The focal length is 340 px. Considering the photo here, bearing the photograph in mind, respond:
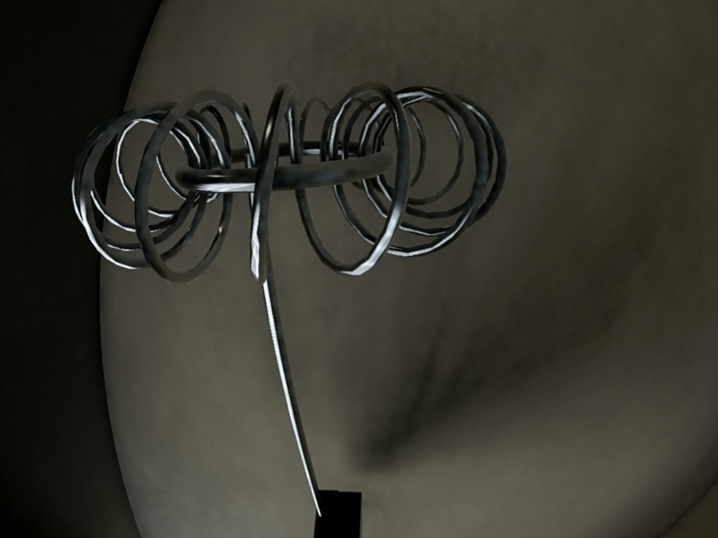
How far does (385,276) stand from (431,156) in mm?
32

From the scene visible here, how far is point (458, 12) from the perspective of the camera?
0.064 meters

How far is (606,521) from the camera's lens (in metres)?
0.140

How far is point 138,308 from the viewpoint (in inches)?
3.63

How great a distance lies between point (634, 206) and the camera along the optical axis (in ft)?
0.253

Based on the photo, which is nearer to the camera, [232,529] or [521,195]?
[521,195]

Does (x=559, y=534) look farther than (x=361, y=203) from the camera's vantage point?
Yes

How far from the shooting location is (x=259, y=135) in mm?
75

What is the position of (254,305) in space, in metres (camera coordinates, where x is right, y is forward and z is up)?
(-0.029, 0.090, -0.010)

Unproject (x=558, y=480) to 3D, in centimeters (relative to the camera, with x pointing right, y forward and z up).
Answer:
(9.3, 11.7, -9.9)

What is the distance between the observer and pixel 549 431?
0.345 feet

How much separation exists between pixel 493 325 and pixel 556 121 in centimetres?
5.9

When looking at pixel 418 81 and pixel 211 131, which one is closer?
pixel 211 131

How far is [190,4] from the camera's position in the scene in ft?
0.207

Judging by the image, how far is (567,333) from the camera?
91 millimetres

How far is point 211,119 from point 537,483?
18.3 cm

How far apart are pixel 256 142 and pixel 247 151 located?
0.020m
